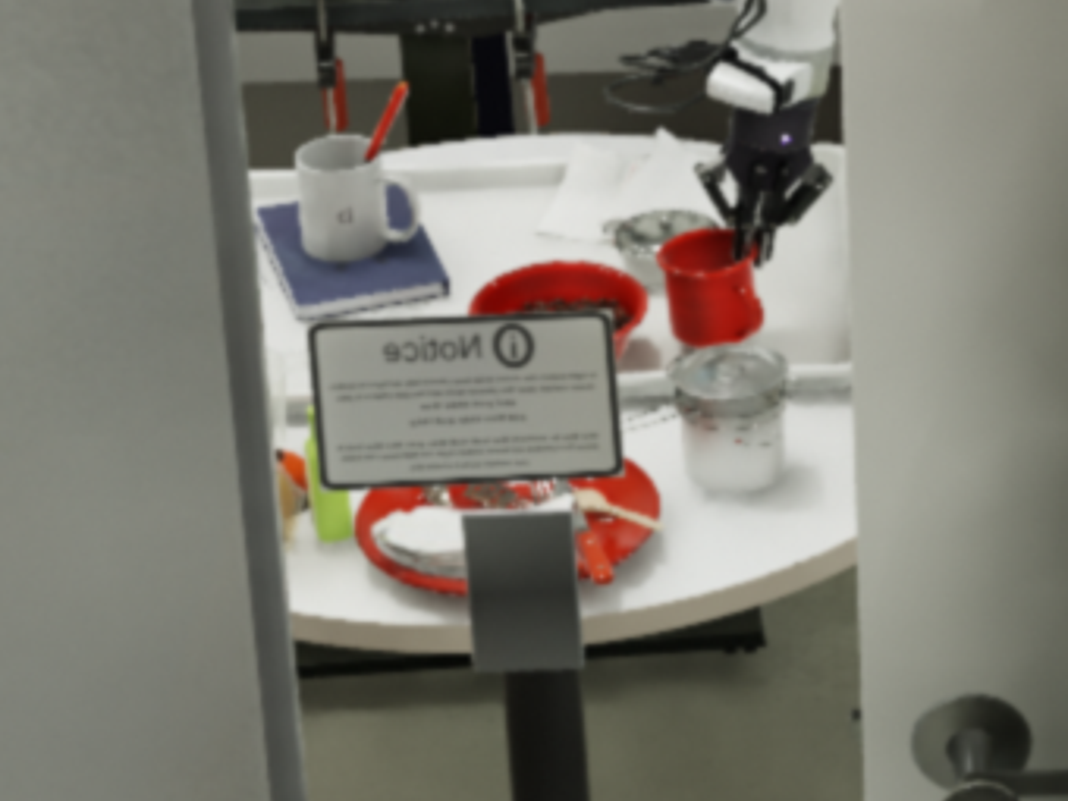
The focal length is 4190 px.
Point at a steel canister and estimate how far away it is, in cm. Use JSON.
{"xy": [727, 450], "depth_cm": 357.1}
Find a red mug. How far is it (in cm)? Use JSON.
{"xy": [705, 256], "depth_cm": 382.5}
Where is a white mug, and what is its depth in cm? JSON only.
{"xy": [343, 212], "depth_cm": 393.8}
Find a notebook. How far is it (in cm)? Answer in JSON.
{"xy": [347, 293], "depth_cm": 390.3}
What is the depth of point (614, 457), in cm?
258.7
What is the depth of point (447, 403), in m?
2.574
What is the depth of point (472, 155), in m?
4.214
